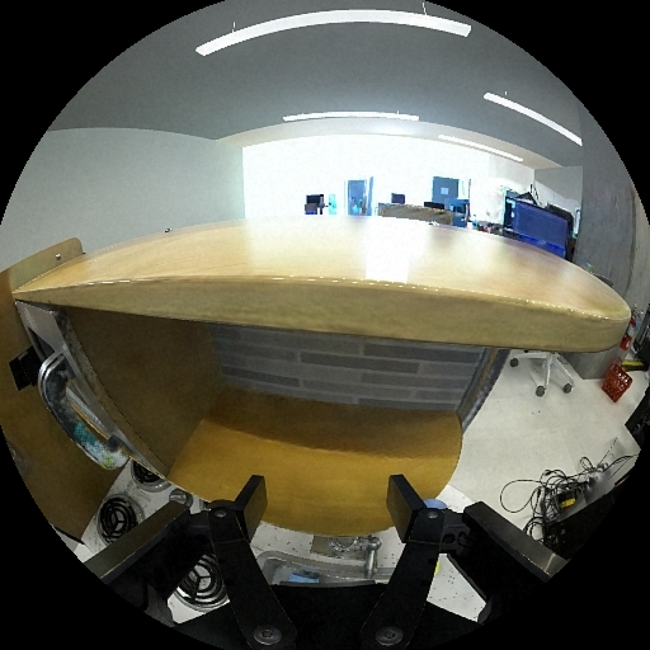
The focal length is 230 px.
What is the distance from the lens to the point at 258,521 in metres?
0.084

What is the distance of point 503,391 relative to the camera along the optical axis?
1.215 metres

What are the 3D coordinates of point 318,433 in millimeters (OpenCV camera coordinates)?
(-6, 100, 199)

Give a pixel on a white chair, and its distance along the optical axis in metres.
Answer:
(540,389), 1.094 metres

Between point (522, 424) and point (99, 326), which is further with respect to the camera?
point (522, 424)

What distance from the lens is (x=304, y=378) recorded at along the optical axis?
0.737 feet

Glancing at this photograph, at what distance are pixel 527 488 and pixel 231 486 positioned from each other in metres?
1.332

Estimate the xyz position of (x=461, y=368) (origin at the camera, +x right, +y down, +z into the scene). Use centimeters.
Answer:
(12.5, 4.0, 18.6)

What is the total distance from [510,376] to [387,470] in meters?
1.790

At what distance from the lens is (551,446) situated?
766mm

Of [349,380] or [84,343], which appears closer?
[84,343]

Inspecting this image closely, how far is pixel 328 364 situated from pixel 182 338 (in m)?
0.133

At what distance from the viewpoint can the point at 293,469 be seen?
16.7cm

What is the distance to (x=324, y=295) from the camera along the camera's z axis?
3.2 cm

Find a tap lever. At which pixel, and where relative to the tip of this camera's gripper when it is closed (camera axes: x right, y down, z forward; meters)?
(372,551), offset (0.067, 0.227, 0.104)

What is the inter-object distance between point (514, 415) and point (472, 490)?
622 millimetres

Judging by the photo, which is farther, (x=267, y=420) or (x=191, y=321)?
(x=267, y=420)

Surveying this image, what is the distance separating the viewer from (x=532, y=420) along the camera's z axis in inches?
37.79

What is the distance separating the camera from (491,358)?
0.531ft
